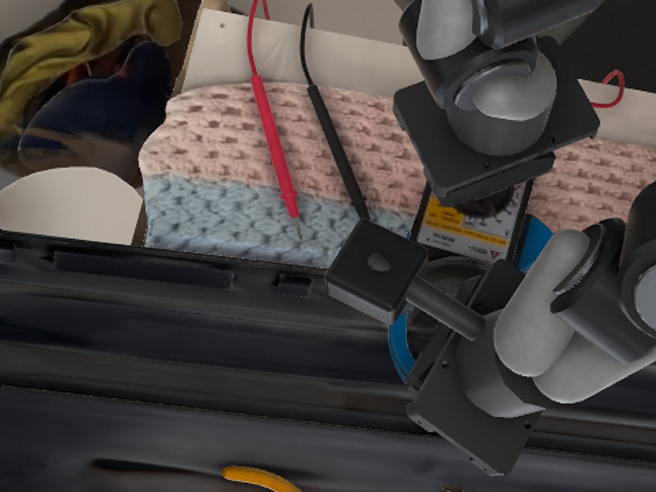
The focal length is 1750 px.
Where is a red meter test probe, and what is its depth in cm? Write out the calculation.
Pixel: (270, 127)
Edge pixels: (258, 75), (300, 241)
Span in pixels = √((300 - 258)² + (241 - 75)²) = 171 px
Actual span ≈ 11.2 cm
Depth = focal length · actual span / span in pixels = 1750 · 11.2 / 171 = 114.6 cm
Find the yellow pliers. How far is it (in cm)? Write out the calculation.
Pixel: (263, 476)
Edge pixels: (223, 469), (297, 488)
Span in pixels = √((297 - 223)² + (488 - 469)²) = 76 px
Actual span ≈ 4.5 cm
Depth = focal length · actual span / span in pixels = 1750 · 4.5 / 76 = 103.6 cm
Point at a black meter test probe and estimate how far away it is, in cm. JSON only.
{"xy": [331, 132], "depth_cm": 110.6}
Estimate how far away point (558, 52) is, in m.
0.99
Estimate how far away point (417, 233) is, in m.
1.05
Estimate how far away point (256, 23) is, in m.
1.14
